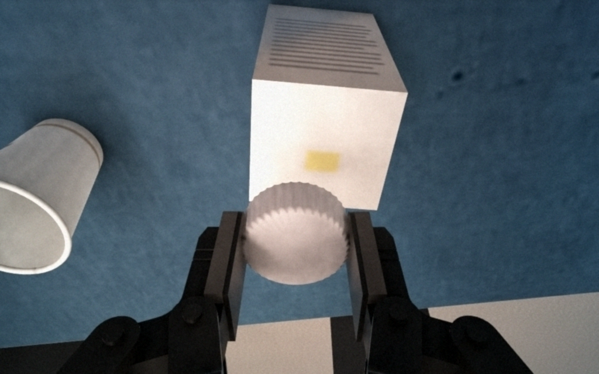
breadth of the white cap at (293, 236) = 3.4 centimetres.
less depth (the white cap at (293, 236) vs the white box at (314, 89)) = The white cap.
